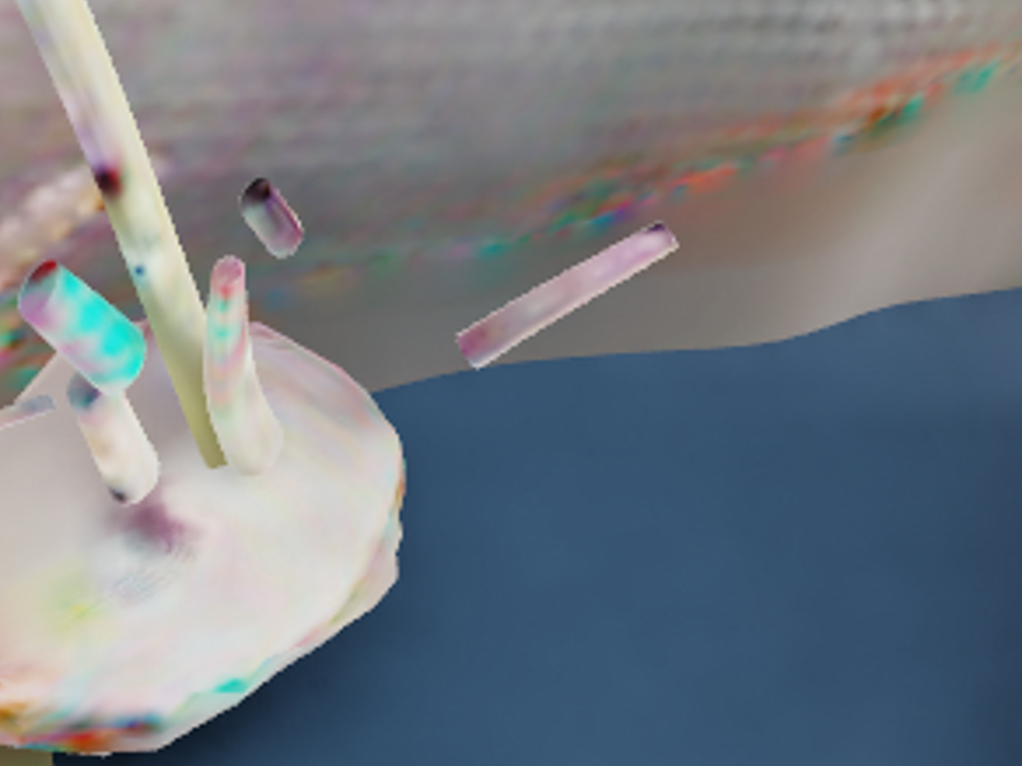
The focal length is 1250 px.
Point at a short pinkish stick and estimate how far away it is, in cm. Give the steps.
Pixel: (516, 320)
Edge pixels: (462, 354), (667, 230)
Size in the image = √((667 - 462)² + (354 - 230)²) = 240 px
Actual size ≈ 5.0 cm
Depth = focal length · actual size / size in the image = 1250 · 5.0 / 240 = 26.0 cm
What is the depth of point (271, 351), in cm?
28.2
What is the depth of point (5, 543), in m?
0.261
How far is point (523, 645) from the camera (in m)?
0.327
